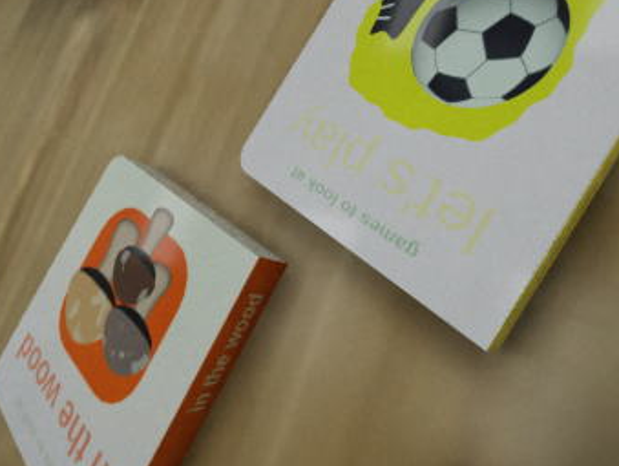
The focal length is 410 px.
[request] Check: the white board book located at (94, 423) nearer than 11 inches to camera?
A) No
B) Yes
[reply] B
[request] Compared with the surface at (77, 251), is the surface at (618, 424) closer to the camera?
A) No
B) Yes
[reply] B
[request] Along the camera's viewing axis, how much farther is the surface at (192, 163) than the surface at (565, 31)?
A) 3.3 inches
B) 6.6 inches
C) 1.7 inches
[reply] A
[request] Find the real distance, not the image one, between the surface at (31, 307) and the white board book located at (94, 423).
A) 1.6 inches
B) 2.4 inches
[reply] B
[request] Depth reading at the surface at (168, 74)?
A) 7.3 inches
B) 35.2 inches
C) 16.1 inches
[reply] A
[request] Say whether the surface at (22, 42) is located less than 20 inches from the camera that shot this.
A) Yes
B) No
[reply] A
